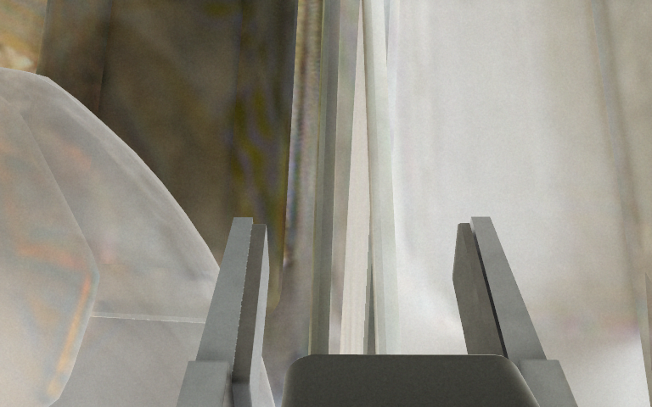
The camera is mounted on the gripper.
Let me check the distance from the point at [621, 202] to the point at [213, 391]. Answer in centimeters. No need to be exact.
20
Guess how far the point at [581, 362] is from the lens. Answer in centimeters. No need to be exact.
24
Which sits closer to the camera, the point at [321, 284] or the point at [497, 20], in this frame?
point at [321, 284]
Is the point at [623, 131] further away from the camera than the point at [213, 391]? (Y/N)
Y.
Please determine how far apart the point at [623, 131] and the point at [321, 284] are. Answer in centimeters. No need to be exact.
14
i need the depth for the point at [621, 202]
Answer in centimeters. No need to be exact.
26
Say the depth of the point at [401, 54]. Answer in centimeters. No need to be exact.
26
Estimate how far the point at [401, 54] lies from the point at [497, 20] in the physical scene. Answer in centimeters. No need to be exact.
4
